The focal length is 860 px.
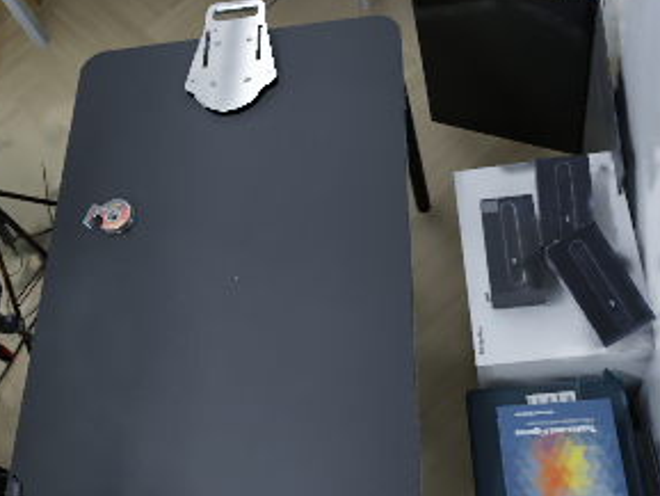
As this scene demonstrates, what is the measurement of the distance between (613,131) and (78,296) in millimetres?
1081

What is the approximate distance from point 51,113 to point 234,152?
139.2cm

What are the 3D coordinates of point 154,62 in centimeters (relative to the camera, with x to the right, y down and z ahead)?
(-37.2, -39.1, 182.2)

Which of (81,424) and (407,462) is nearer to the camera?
(407,462)

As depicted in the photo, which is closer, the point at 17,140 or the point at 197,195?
the point at 197,195

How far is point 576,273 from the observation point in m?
1.509

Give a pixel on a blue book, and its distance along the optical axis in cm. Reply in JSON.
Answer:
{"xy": [576, 444], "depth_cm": 152.4}

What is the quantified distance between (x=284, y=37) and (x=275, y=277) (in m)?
0.549

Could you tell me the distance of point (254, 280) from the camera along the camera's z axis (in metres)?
1.537

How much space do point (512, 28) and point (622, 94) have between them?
0.351m

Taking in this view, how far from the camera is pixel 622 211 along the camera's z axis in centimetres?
168.0

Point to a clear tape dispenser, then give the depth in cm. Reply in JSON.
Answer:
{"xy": [110, 225], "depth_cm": 163.4}

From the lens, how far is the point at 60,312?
1.587 meters

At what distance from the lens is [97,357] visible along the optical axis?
1.528m

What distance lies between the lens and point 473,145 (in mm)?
2457

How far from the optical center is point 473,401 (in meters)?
1.642

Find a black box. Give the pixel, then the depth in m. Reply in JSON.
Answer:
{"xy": [514, 220], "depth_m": 1.632}

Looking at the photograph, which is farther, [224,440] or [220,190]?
[220,190]

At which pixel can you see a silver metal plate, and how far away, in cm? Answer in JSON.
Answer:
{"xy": [224, 74], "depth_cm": 174.4}

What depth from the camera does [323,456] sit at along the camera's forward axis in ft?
4.489

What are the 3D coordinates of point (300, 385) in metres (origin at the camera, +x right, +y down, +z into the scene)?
(-0.049, 0.227, 1.430)
